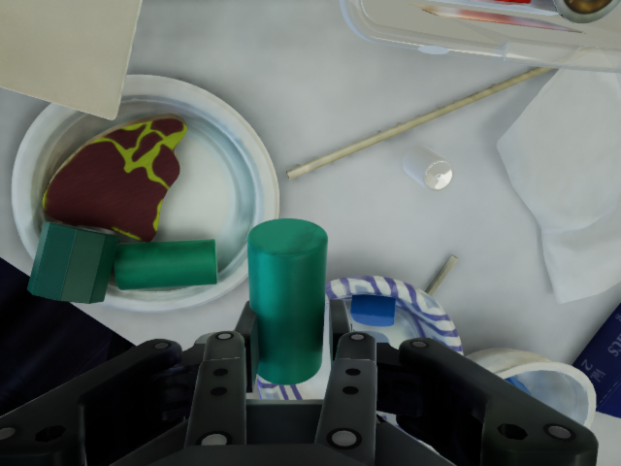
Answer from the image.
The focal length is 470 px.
What is the depth separation between the green cylinder at pixel [283, 338] and the blue half round block at pixel [386, 308], the farther of the two? Roughly is fine.
Answer: The additional distance from the camera to the blue half round block at pixel [386, 308], beyond the green cylinder at pixel [283, 338], is 15 centimetres.
Along the viewing direction, how far away is pixel [116, 440]? Roughly is fine.
Answer: Relative to the camera, pixel [116, 440] sits at a depth of 12 centimetres.
distance camera the wooden stick at pixel [535, 71]
Roughly is fine.
Answer: In camera coordinates, the wooden stick at pixel [535, 71] has a depth of 31 centimetres.
What distance is the toy steak at pixel [139, 174] from the camera at? Roughly is fine.
Answer: The depth of the toy steak at pixel [139, 174] is 27 centimetres.
The translucent cylinder at pixel [441, 170] is how far from the camera? Roughly is fine.
Answer: The translucent cylinder at pixel [441, 170] is at a depth of 30 centimetres.
Tell me the distance between the translucent cylinder at pixel [441, 170] and the toy steak at pixel [139, 174]. Roughly is fine.
Answer: The distance of the translucent cylinder at pixel [441, 170] from the toy steak at pixel [139, 174] is about 18 centimetres.
